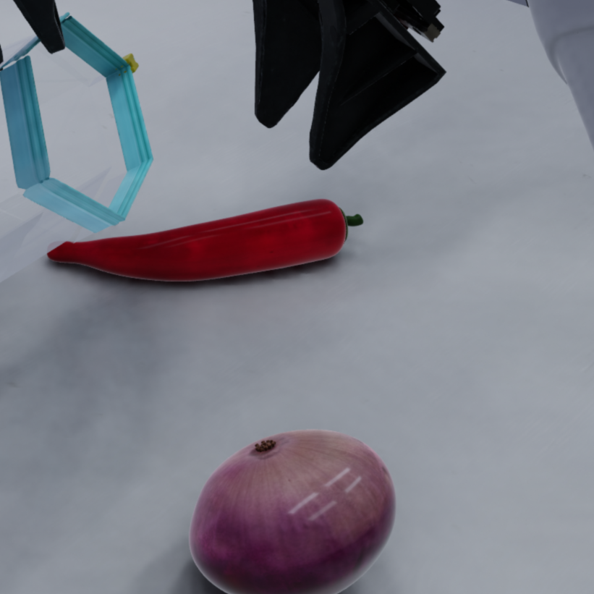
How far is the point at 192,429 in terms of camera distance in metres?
0.633

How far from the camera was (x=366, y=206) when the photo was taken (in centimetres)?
84.6

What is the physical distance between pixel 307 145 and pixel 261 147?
0.106 ft

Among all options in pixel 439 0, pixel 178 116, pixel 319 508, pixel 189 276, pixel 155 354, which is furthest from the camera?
pixel 439 0

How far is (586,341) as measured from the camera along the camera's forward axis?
0.741 meters

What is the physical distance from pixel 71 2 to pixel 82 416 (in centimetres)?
54.3

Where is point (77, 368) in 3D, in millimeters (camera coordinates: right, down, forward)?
(-105, 34, 663)

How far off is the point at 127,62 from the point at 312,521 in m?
0.256

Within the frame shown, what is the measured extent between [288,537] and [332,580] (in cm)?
2.4

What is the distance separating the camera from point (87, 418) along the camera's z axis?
2.069 feet

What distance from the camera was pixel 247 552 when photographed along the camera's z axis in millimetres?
499

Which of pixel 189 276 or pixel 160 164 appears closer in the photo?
pixel 189 276

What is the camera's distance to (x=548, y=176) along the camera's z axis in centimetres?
91.6

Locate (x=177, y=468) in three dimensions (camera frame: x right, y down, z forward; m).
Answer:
(-0.052, 0.075, 0.608)

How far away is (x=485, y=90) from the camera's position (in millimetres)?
1034

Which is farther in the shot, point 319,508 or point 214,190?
point 214,190

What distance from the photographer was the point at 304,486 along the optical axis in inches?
19.76
